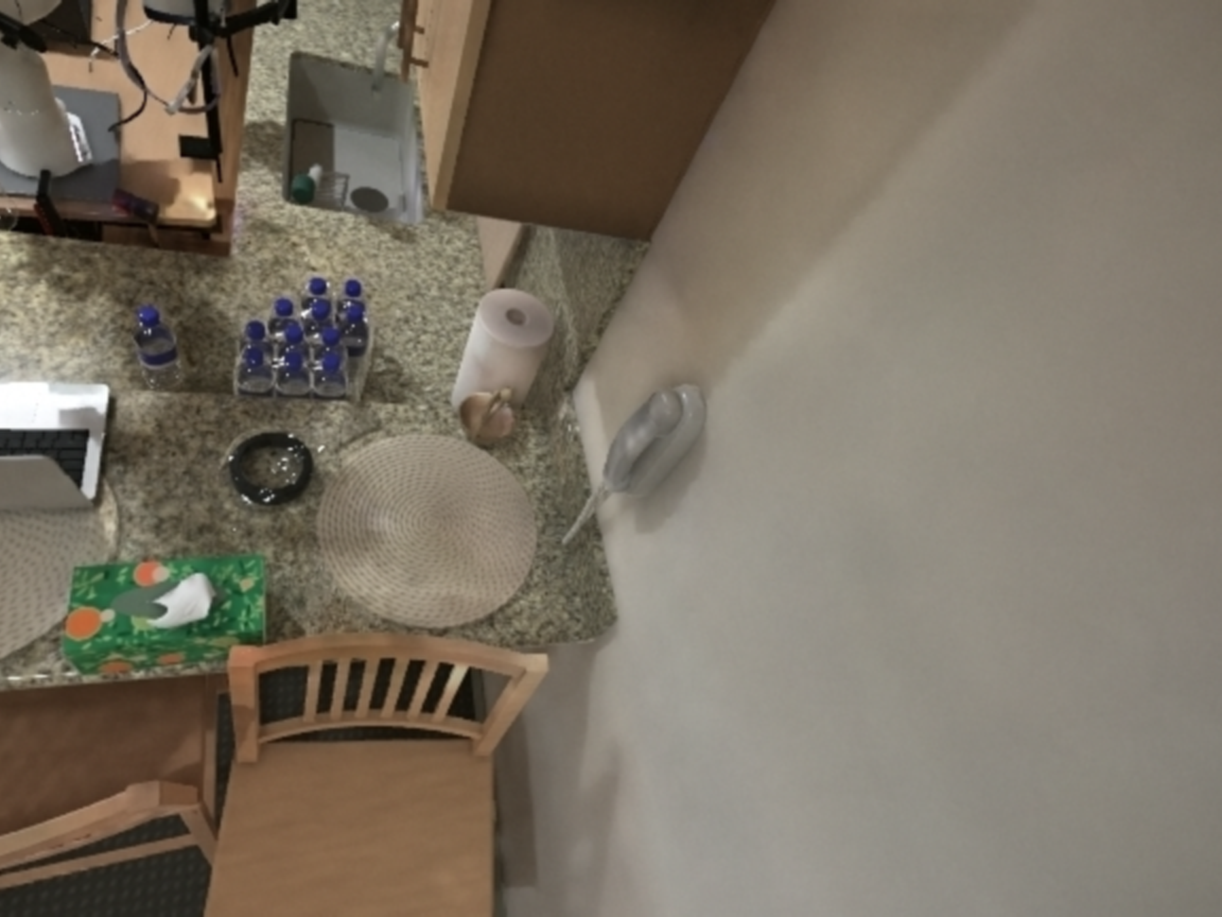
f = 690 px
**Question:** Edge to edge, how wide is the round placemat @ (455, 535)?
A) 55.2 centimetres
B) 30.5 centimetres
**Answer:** B)

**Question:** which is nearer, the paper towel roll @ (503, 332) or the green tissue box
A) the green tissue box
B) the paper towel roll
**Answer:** A)

